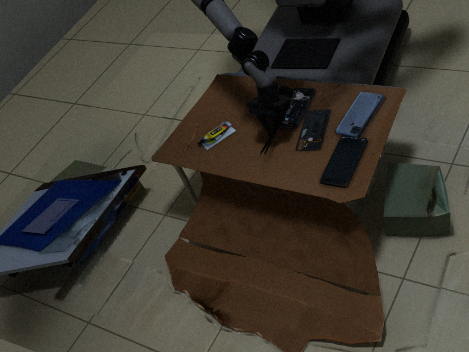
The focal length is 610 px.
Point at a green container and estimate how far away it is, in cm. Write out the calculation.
Pixel: (420, 214)
Edge pixels: (416, 236), (418, 164)
Size in pixels = √((418 - 416)² + (236 - 164)²) = 72 px
Actual size ≈ 19.7 cm
Depth = focal length × actual size / size in pixels = 610 × 19.7 / 72 = 166.9 cm
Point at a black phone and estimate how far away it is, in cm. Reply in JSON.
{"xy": [346, 149], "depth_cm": 154.8}
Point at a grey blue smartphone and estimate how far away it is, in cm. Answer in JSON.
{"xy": [356, 117], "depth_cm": 161.6}
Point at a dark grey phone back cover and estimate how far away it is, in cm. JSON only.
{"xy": [318, 128], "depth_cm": 163.9}
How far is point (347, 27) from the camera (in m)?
2.028
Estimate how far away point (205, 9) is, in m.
1.609
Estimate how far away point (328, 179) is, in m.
1.498
